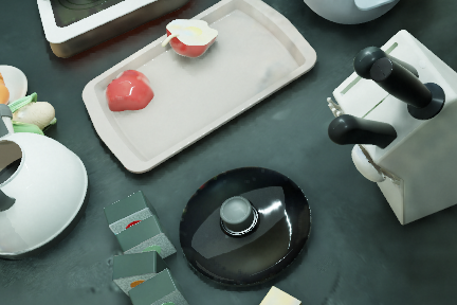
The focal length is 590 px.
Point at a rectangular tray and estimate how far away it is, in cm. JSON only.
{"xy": [184, 90], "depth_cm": 60.6}
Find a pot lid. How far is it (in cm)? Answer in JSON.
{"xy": [224, 214], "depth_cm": 47.9}
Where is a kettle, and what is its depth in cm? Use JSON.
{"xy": [4, 193], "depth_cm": 51.0}
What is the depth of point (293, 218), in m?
0.481
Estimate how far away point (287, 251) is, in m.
0.468
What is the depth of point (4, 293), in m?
0.534
